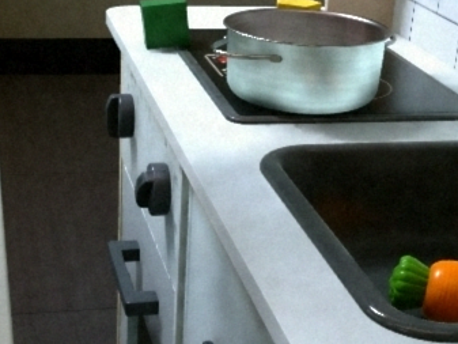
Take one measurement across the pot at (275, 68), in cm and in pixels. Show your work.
Real span ≈ 12.0 cm
Edge pixels: (212, 52), (381, 67)
Span in the image = √((381 - 212)² + (67 - 52)²) = 170 px
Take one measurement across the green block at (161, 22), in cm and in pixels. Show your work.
Real span ≈ 3.8 cm
Edge pixels: (142, 25), (187, 20)
Span in the image = √((187 - 142)² + (25 - 20)²) = 45 px
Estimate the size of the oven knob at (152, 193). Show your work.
Real span ≈ 3.8 cm
Edge pixels: (152, 163), (152, 215)
Span in the image = 215 - 163 = 52 px
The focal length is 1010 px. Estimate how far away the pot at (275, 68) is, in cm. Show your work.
Depth = focal length · real span / span in the image = 1010 · 12.0 / 170 = 71.3 cm
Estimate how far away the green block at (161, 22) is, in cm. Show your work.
Depth = focal length · real span / span in the image = 1010 · 3.8 / 45 = 85.3 cm
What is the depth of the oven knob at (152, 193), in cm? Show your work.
Depth = focal length · real span / span in the image = 1010 · 3.8 / 52 = 73.8 cm
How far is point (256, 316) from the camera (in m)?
0.51
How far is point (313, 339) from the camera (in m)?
0.43
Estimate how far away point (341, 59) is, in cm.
68.3
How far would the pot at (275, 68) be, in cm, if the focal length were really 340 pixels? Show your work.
Depth = focal length · real span / span in the image = 340 · 12.0 / 170 = 24.0 cm
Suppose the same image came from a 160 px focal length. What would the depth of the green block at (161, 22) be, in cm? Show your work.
Depth = focal length · real span / span in the image = 160 · 3.8 / 45 = 13.5 cm
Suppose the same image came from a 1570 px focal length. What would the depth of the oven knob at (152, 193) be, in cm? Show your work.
Depth = focal length · real span / span in the image = 1570 · 3.8 / 52 = 114.7 cm
